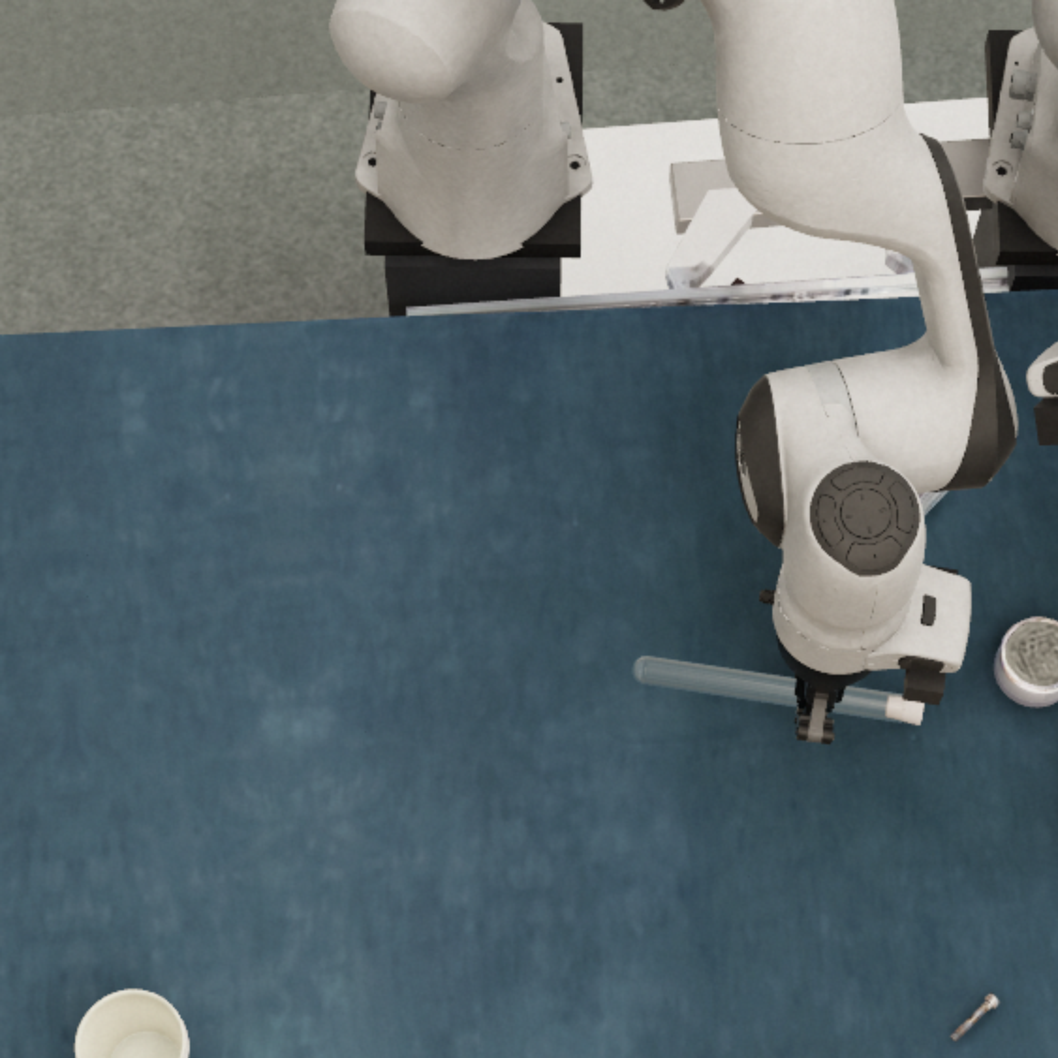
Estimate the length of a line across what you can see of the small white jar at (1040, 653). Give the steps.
Actual span: about 6.3 cm
Endpoints: (1019, 696), (1056, 622)
Span in pixels = sqrt((1056 - 1019)^2 + (696 - 622)^2) = 83 px
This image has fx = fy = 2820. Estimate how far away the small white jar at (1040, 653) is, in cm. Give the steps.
Depth = focal length * actual span / span in pixels = 2820 * 6.3 / 83 = 214.0 cm
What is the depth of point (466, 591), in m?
2.126
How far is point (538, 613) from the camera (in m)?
2.121
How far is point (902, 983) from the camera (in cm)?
202.3
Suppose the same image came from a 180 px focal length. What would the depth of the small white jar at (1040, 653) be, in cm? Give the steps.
Depth = focal length * actual span / span in pixels = 180 * 6.3 / 83 = 13.7 cm
